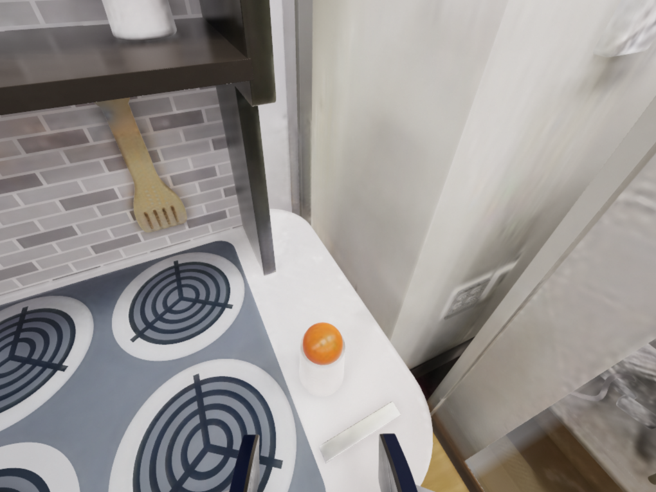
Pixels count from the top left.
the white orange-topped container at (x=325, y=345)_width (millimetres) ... 31
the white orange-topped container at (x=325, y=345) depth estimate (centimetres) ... 19.6
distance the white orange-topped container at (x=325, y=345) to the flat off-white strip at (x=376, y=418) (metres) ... 0.071
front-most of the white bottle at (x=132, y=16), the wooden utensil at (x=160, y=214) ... white bottle
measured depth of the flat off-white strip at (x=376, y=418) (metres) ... 0.214
